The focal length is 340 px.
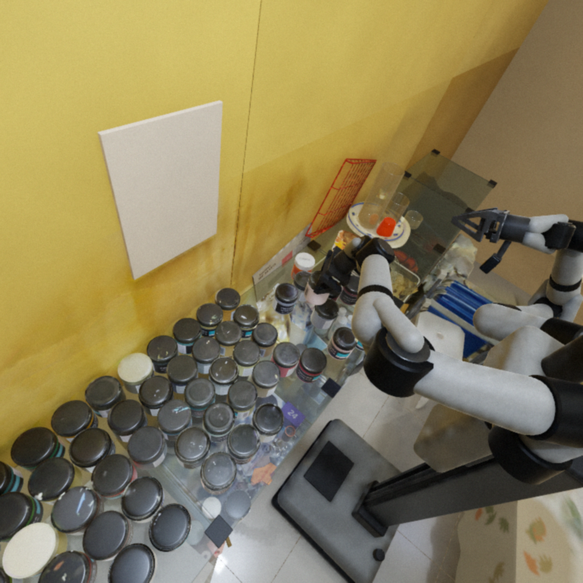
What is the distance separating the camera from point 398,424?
1.917 metres

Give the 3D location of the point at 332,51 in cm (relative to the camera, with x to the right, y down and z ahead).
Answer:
(8.3, -48.9, 69.0)

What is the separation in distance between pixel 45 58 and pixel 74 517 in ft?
2.204

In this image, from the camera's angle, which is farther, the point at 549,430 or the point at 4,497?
the point at 4,497

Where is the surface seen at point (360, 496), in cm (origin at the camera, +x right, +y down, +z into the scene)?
(29.7, 88.6, 146.5)

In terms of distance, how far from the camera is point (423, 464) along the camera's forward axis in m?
1.080

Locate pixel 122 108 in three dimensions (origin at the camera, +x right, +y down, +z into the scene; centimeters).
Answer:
(-21.2, -22.9, 42.5)

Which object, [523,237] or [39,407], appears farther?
[523,237]

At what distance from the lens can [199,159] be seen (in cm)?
57.2

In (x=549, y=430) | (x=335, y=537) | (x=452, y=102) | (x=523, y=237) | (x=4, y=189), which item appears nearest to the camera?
(x=4, y=189)

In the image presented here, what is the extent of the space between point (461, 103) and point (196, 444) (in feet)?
7.106

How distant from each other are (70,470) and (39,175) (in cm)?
52.1

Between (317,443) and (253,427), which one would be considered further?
(317,443)

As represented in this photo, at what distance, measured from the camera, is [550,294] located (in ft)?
2.945

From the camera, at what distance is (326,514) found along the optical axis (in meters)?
1.396

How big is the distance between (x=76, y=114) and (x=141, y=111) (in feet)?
0.277

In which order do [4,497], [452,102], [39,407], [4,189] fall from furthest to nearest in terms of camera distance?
[452,102], [39,407], [4,497], [4,189]

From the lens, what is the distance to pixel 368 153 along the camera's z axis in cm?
122.1

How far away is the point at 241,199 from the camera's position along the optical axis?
0.755 metres

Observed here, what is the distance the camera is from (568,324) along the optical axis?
691 millimetres

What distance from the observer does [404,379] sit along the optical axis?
1.481 feet

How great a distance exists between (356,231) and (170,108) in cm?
91.5

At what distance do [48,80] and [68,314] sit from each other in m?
0.355
